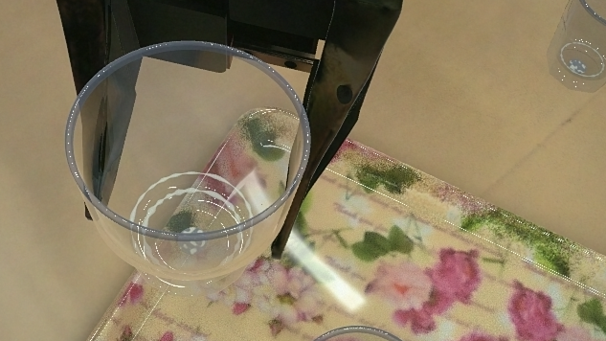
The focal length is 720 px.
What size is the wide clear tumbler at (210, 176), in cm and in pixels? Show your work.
True size ≈ 8.8 cm
Endpoints: (100, 70), (274, 238)
Size in pixels = sqrt((274 - 100)^2 + (238 - 70)^2) = 242 px
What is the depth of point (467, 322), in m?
0.397
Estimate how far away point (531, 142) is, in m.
0.484
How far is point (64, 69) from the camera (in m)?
0.460
